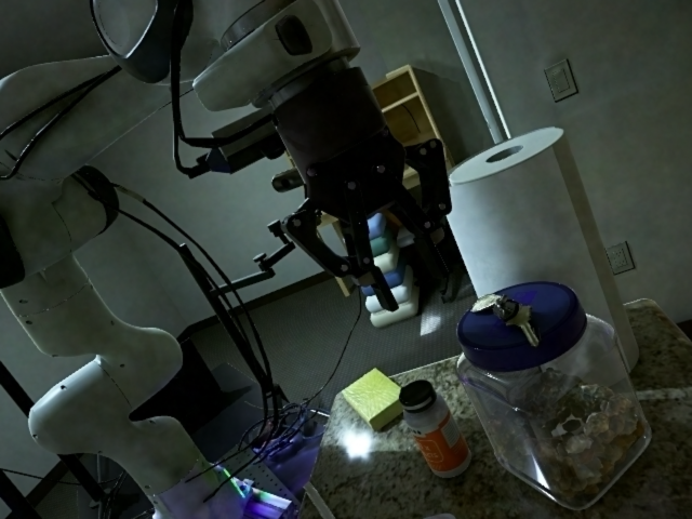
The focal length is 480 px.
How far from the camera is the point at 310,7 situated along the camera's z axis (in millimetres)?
297

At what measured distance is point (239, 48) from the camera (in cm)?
26.4

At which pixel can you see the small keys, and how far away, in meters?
(509, 311), 0.431 meters

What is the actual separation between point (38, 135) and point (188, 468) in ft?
2.015

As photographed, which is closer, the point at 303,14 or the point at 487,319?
the point at 303,14

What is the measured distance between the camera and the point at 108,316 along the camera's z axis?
0.762 m

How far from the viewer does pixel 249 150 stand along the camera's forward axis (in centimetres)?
40.2

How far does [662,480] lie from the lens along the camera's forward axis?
42.3 cm

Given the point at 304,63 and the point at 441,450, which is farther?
the point at 441,450

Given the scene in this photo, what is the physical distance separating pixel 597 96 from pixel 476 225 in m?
1.395

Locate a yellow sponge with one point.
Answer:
(371, 388)

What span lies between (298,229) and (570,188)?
0.309 m

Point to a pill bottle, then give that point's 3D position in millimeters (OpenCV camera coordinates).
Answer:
[446,444], at (109, 202, 520)

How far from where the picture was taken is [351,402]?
28.61 inches

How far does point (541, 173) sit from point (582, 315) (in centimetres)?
14.7

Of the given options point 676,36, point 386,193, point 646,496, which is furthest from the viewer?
point 676,36

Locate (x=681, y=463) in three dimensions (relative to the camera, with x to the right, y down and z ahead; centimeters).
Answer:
(30.1, 18.3, 42.8)

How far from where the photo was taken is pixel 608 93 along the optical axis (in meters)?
1.600

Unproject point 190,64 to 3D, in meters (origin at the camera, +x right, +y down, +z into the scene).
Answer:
(-0.118, -0.148, 0.362)

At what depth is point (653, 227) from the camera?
1.735 m

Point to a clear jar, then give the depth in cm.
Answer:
(543, 423), 39.9 cm
